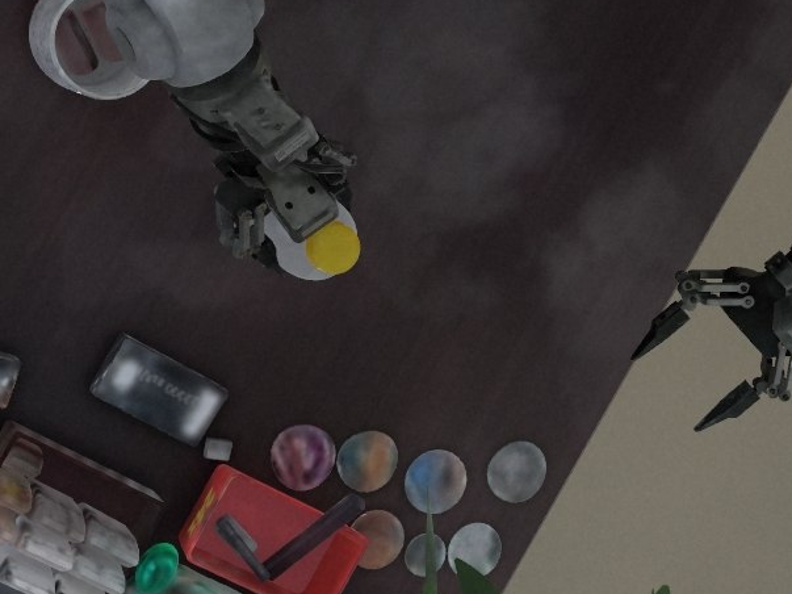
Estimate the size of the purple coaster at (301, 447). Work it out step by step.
Physical size ≈ 5.9 cm
Opposite edges: (283, 484), (320, 429)
Size in pixels = √((320 − 283)² + (484 − 429)²) = 66 px
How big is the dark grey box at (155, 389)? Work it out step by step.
Physical size ≈ 10.7 cm
Opposite edges: (103, 361), (212, 419)
Size in pixels = √((212 − 103)² + (419 − 361)²) = 123 px
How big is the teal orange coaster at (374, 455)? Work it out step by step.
Physical size ≈ 5.8 cm
Opposite edges: (345, 482), (390, 437)
Size in pixels = √((390 − 345)² + (482 − 437)²) = 64 px
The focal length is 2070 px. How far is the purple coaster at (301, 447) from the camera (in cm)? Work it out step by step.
Distance = focal length × physical size / size in pixels = 2070 × 5.9 / 66 = 185.0 cm
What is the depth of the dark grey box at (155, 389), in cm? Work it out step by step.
Distance = focal length × physical size / size in pixels = 2070 × 10.7 / 123 = 180.1 cm
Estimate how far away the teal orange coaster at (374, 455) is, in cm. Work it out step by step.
Distance = focal length × physical size / size in pixels = 2070 × 5.8 / 64 = 187.6 cm
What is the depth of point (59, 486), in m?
1.761
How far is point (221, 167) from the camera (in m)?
1.517
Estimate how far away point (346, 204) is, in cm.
163.4
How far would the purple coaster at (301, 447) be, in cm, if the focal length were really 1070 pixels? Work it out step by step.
Distance = focal length × physical size / size in pixels = 1070 × 5.9 / 66 = 95.7 cm
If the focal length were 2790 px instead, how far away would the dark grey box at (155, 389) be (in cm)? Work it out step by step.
Distance = focal length × physical size / size in pixels = 2790 × 10.7 / 123 = 242.7 cm
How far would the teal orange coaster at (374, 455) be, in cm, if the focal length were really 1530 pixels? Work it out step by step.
Distance = focal length × physical size / size in pixels = 1530 × 5.8 / 64 = 138.7 cm
